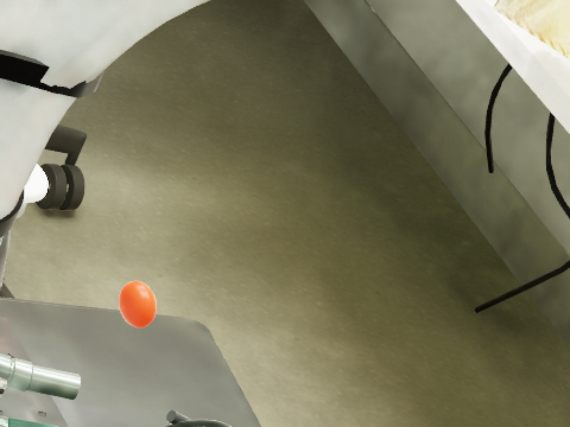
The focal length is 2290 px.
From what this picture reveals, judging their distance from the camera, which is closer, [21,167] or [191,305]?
[21,167]

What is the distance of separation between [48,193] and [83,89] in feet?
6.775

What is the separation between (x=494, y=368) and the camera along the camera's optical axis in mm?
3180

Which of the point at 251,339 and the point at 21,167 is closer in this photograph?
the point at 21,167

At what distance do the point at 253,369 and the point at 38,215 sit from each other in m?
0.361

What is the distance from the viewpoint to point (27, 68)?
0.957 m

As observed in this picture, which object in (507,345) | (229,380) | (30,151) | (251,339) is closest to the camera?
(30,151)

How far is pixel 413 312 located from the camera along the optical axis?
3.217m

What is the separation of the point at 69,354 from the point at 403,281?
1.961 meters

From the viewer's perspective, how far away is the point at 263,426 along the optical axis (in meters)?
2.827

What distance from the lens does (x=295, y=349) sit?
3007mm

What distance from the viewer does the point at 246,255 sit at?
3159mm

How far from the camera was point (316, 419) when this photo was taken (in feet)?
9.481

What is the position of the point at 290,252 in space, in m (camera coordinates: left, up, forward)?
(-0.008, -0.054, 3.217)

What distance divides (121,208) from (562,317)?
680 millimetres

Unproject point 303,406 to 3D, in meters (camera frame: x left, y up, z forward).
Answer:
(-0.023, -0.245, 2.902)

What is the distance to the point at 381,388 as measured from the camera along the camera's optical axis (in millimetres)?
3015

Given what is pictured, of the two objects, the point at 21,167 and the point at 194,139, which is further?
the point at 194,139

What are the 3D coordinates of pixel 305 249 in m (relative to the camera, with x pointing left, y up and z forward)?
(-0.029, -0.051, 3.240)

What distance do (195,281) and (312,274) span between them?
0.214 meters

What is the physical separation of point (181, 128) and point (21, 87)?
2427mm

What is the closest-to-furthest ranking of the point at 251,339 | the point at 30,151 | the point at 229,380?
the point at 30,151, the point at 229,380, the point at 251,339

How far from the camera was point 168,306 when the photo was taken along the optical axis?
2.967 metres
